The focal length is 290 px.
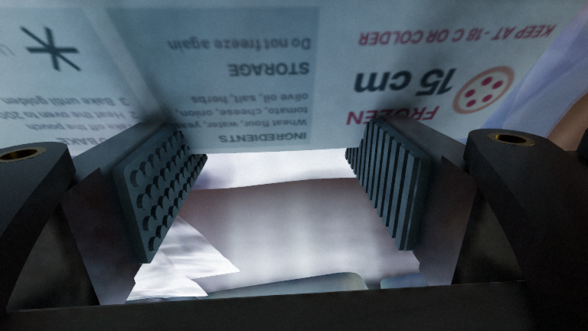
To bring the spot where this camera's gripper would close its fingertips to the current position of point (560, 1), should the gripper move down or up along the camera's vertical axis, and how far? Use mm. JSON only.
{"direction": "up", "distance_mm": 18}

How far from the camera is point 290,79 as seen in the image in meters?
0.068

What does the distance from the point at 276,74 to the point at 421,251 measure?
0.049 meters

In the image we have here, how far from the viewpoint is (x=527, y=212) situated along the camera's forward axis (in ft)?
0.085

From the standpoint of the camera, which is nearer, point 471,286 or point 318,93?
point 471,286

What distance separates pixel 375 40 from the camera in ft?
0.201

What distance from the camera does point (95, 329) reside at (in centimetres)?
2.2

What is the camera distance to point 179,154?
0.258 ft

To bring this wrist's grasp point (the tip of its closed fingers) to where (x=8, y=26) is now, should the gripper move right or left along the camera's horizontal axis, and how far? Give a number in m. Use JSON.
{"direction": "left", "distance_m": 0.047}

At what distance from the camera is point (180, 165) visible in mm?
81

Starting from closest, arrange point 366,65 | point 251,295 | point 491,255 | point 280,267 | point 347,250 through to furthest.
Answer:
point 491,255
point 366,65
point 347,250
point 280,267
point 251,295

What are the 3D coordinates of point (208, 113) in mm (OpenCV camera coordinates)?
(-22, -14, 75)

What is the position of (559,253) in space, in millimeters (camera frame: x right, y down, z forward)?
(19, 6, 21)

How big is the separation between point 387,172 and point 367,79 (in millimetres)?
23

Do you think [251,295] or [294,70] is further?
[251,295]

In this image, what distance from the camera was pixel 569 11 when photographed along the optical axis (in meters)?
0.060

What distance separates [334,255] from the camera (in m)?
0.261

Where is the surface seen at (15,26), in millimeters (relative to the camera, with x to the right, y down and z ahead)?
(-52, -26, 55)

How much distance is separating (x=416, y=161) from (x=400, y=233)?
1.7 cm

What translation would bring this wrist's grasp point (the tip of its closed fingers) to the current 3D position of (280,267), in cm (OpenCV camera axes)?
(-0.6, 11.1, 16.4)

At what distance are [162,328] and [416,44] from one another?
6.7cm

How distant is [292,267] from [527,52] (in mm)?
253

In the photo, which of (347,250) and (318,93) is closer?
(318,93)

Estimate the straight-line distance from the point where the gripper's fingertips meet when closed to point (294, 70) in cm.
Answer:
4.8

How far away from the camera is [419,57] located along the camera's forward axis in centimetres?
6.6

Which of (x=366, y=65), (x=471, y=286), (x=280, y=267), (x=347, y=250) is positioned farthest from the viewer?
(x=280, y=267)

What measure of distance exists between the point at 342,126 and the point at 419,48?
28 millimetres
